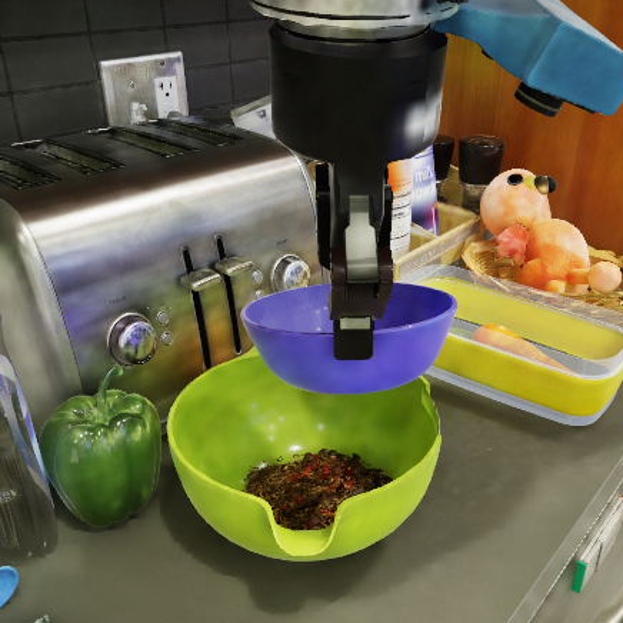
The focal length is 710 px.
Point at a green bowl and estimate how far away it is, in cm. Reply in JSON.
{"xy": [217, 405], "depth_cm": 54.4}
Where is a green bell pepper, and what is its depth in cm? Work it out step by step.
Position in the image: (106, 442)
Edge pixels: (68, 400), (146, 504)
Apparent span = √((146 − 68)² + (504 − 400)²) = 130 px
True span ≈ 9.3 cm
Distance from the camera = focal length × true span / apparent span = 710 × 9.3 / 130 = 50.8 cm
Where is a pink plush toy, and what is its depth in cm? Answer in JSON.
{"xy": [563, 263], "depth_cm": 77.0}
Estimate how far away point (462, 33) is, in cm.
28.4
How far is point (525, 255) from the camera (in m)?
0.803
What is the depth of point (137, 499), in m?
0.512
